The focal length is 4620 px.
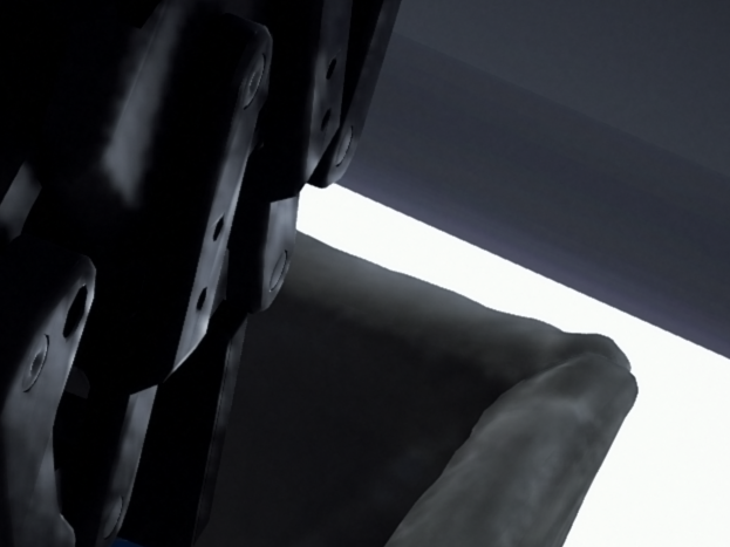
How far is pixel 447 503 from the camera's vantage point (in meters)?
0.62

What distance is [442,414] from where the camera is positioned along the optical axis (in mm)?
652

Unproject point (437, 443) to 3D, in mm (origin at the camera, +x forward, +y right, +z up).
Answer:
(658, 10, -24)

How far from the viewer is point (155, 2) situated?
0.47m

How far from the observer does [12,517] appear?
1.546 feet

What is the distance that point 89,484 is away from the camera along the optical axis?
20.00 inches

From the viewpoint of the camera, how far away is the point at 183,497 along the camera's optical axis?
0.57 metres

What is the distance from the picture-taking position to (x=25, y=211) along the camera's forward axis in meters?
0.47

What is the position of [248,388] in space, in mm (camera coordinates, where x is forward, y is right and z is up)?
(670, -17, -17)

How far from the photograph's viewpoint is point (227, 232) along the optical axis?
0.50m

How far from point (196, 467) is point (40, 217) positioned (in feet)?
0.28

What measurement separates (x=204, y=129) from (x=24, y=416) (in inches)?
1.67

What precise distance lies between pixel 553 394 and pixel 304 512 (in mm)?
55

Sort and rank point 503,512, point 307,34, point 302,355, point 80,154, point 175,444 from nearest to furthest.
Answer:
point 80,154
point 307,34
point 175,444
point 503,512
point 302,355

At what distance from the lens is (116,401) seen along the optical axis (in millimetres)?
503

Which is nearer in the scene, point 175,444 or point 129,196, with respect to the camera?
point 129,196

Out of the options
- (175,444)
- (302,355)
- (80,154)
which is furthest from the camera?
(302,355)

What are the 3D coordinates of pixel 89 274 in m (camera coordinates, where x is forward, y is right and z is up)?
(0.465, -0.028, 0.000)

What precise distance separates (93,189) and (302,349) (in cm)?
18.8

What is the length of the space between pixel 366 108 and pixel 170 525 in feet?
0.19

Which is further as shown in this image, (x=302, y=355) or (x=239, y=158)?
(x=302, y=355)

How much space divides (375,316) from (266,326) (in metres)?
0.02
